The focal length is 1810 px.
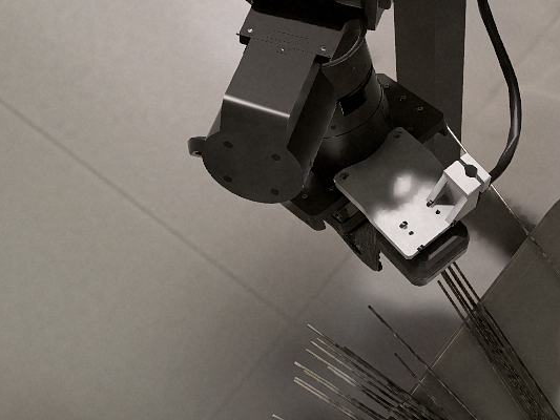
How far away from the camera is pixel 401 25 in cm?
148.8

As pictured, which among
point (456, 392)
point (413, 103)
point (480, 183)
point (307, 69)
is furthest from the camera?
point (456, 392)

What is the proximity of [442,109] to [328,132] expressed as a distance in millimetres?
612

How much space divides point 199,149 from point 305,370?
0.25m

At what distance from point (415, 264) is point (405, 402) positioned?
171mm

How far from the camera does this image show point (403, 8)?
1.46 metres

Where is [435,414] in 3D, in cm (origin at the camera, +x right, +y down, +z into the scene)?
(9.8, 12.9, 114.1)

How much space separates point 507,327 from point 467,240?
0.543 feet

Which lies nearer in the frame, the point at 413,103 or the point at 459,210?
the point at 459,210

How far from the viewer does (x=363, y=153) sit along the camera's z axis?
1.03 meters

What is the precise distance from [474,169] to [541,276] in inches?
7.86

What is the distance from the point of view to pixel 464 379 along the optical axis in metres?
1.15

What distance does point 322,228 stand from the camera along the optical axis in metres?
1.03

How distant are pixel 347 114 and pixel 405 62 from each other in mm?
550

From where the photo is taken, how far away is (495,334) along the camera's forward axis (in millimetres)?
1158

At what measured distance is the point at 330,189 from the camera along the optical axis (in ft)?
3.39

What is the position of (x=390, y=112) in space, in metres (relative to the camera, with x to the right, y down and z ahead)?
(0.065, -0.057, 1.066)

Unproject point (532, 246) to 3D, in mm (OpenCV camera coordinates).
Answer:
(164, 24, 1181)

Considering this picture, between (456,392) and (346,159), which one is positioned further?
(456,392)

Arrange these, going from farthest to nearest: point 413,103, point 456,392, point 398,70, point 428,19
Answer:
point 398,70 > point 428,19 > point 456,392 > point 413,103

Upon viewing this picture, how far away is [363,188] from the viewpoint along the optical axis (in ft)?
3.34

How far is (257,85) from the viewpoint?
36.30 inches

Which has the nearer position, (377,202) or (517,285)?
(377,202)
